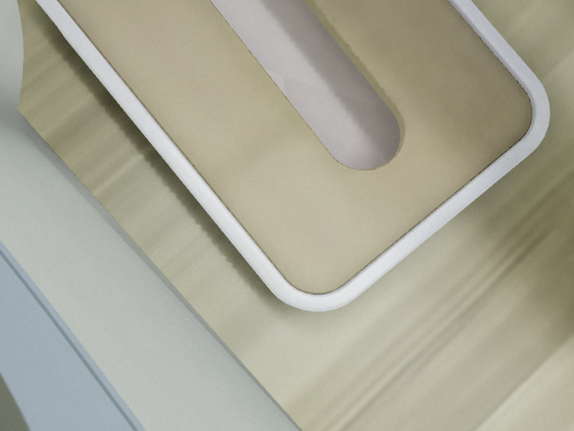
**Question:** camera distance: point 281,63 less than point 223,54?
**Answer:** No.

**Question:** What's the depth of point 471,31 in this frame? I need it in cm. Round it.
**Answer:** Roughly 28 centimeters from the viewpoint.

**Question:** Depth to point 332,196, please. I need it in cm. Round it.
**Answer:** Roughly 27 centimeters from the viewpoint.

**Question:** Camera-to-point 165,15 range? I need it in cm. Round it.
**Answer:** 28 centimeters.

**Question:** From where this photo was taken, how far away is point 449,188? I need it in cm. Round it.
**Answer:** Estimated at 27 centimeters.

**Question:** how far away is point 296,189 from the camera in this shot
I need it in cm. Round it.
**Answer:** I'd estimate 27 centimeters.

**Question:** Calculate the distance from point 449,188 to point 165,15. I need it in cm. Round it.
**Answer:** roughly 12 centimeters

